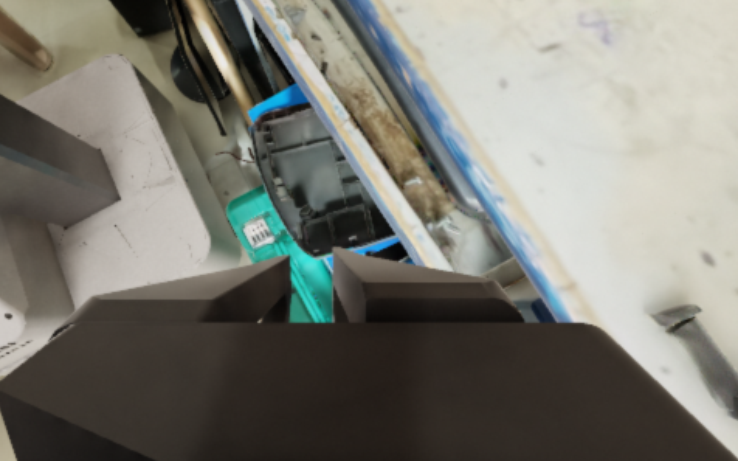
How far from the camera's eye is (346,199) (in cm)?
62.1

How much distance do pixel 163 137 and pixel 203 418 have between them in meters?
0.826

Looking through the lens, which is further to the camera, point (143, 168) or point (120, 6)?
point (120, 6)

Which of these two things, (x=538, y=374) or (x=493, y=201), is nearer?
(x=538, y=374)

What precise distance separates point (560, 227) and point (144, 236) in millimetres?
746

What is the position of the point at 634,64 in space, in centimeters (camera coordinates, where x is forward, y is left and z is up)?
(14.4, -8.9, 5.7)

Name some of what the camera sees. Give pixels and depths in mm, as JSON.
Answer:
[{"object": "wooden stick", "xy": [241, 93], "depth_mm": 825}]

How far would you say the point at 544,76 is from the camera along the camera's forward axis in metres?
0.143

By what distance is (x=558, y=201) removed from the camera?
0.136 metres

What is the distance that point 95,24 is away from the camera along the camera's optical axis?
3.456 ft

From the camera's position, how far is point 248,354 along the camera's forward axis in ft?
0.148

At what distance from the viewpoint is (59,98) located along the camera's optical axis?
753mm

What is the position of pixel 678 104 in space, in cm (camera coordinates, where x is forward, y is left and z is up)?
(14.2, -10.0, 4.2)

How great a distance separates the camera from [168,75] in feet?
3.370

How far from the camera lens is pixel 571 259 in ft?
0.436

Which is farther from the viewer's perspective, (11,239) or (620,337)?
(11,239)

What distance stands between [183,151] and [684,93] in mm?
863
